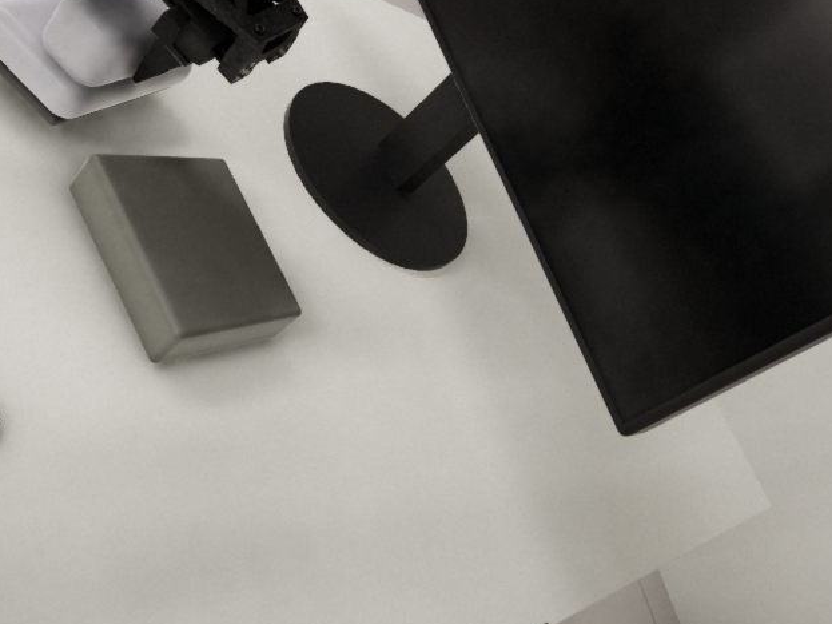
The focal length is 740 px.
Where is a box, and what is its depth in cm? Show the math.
Position in the image: (231, 281)
Edges: (140, 155), (231, 347)
Size in pixels = √((231 - 140)² + (347 - 155)²) = 212 px
Actual size ≈ 12.5 cm
Distance = focal length · actual size / size in pixels = 740 · 12.5 / 212 = 43.6 cm
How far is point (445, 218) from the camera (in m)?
0.695
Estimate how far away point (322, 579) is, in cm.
41.9
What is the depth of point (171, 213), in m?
0.428
